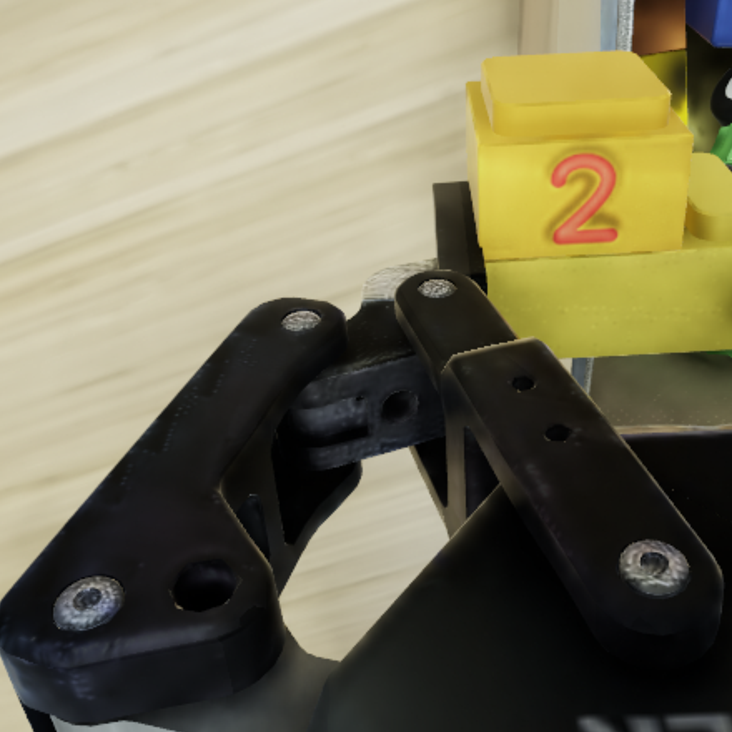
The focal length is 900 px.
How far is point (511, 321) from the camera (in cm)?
14.6
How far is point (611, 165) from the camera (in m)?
0.133
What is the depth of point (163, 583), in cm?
8.1
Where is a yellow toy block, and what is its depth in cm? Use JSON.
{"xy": [563, 150], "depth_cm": 13.2}
